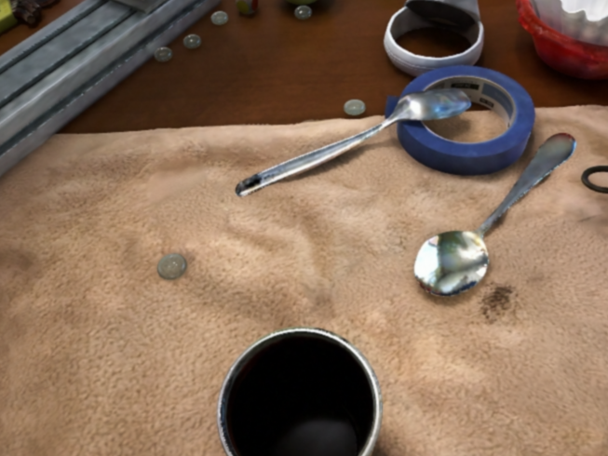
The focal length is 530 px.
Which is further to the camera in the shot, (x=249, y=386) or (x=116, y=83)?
(x=116, y=83)

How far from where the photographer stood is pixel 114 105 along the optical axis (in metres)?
0.498

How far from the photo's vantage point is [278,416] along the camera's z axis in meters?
0.308

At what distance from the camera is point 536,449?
0.956 feet

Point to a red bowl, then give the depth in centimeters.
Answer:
(605, 67), 44.5 centimeters

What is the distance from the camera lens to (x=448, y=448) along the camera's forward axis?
0.966 ft

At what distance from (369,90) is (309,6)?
0.152 meters

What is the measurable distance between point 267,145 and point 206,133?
5.8 cm

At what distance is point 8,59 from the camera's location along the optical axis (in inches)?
19.07

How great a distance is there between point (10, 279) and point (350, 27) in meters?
0.390

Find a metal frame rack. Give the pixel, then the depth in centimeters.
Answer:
(70,72), 46.6 centimeters

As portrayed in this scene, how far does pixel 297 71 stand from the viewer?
508mm

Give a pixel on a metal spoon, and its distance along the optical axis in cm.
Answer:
(455, 260), 36.7 cm

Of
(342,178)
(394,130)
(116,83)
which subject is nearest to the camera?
(342,178)

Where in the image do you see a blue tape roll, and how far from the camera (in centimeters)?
[520,124], 40.7 centimeters

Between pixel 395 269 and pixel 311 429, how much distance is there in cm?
12.3

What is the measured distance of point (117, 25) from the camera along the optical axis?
0.503m

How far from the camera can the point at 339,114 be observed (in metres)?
0.468

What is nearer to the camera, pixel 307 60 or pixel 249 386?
pixel 249 386

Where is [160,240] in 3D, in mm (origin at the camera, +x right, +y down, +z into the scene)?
(-107, 9, 394)

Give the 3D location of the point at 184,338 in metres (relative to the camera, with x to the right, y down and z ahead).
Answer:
(-0.079, 0.073, 0.350)
